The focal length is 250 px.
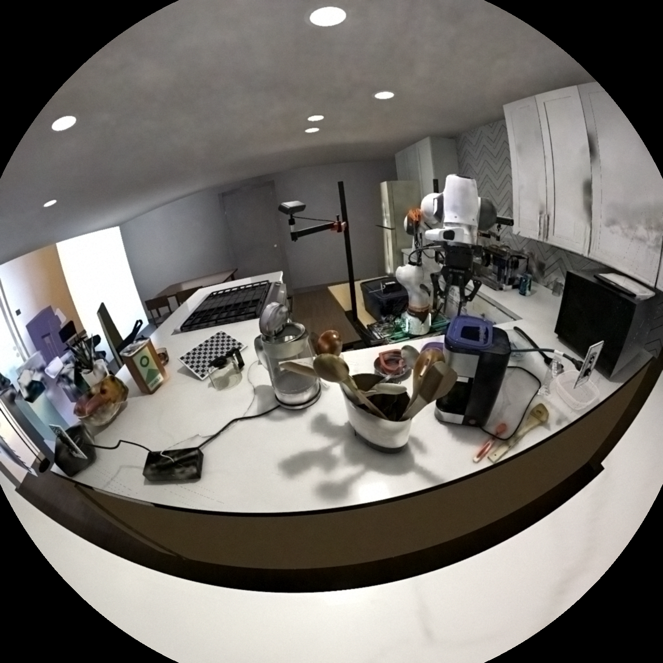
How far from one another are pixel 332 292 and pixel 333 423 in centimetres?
156.4

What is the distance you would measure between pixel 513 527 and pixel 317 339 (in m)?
1.516

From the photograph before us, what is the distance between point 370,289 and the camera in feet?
5.247

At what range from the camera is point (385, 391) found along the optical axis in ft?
1.795

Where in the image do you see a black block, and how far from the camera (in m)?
[164, 468], 0.525 m

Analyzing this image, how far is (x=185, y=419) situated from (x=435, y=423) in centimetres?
82.9

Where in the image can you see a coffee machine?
(474,400)

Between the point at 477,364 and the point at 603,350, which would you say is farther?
the point at 603,350

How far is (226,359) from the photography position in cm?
91.0

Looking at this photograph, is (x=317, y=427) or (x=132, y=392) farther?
(x=132, y=392)

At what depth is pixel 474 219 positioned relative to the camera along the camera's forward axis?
48.1 centimetres

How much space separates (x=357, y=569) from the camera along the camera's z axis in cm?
86.6

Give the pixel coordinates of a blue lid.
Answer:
[474, 321]

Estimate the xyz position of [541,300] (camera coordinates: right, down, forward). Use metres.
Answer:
(1.340, -0.197, 1.205)

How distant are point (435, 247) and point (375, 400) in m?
0.423

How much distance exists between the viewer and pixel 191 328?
4.921ft

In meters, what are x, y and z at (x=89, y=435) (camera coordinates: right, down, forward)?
(-0.948, 0.406, 0.595)

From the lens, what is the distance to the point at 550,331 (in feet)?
2.993

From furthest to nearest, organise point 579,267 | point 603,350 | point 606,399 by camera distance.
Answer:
1. point 579,267
2. point 603,350
3. point 606,399

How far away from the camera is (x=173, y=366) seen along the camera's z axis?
3.561 ft
